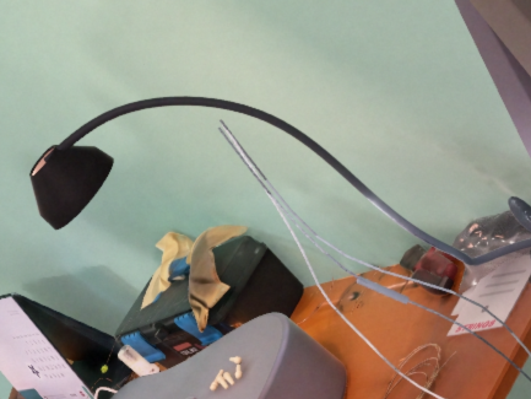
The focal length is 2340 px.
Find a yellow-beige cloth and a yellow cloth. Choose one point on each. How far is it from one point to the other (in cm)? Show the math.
Yellow-beige cloth: pixel (204, 257), depth ≈ 267.4 cm
Yellow cloth: pixel (177, 252), depth ≈ 279.7 cm
Offset across the image ≈ 4.2 cm
Depth offset = 279.7 - 267.4 = 12.3 cm
Total distance = √(offset across the image² + depth offset²) = √(4.2² + 12.3²) = 13.0 cm
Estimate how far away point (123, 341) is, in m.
2.824
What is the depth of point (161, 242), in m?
2.831
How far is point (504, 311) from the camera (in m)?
2.241
